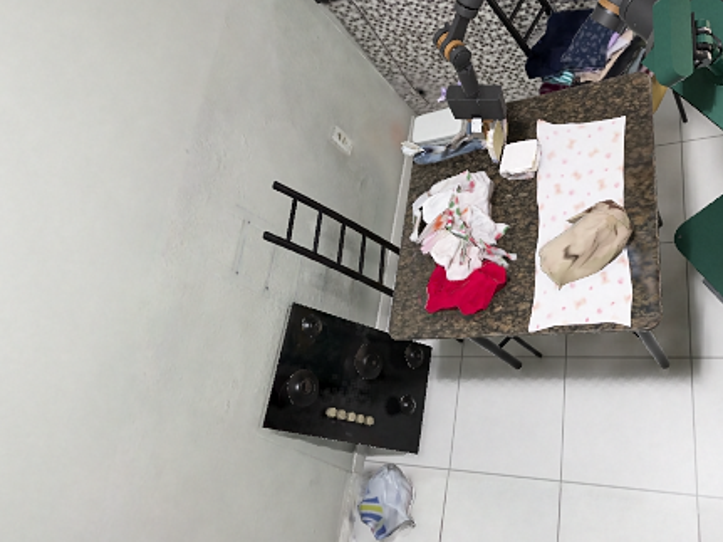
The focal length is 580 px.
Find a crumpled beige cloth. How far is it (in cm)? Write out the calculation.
Location: (574, 247)
Endpoints: (546, 273), (626, 213)
Apparent size = sqrt((626 - 546)^2 + (273 - 213)^2) = 100 px
True size ≈ 25.0 cm
Depth = focal length * true size / apparent size = 580 * 25.0 / 100 = 145.0 cm
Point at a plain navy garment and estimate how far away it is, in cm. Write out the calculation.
Location: (561, 22)
Endpoints: (536, 78), (572, 10)
Apparent size = sqrt((572 - 536)^2 + (78 - 10)^2) = 77 px
True size ≈ 25.0 cm
Depth = focal length * true size / apparent size = 580 * 25.0 / 77 = 188.3 cm
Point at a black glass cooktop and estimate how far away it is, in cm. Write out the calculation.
Location: (369, 395)
Endpoints: (339, 441), (367, 325)
Apparent size = sqrt((367 - 339)^2 + (441 - 325)^2) = 119 px
True size ≈ 44.5 cm
Depth = focal length * true size / apparent size = 580 * 44.5 / 119 = 216.9 cm
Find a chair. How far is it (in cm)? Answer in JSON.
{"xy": [297, 195], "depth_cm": 174.8}
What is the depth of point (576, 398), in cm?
215.8
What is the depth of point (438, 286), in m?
1.64
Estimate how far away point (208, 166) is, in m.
1.89
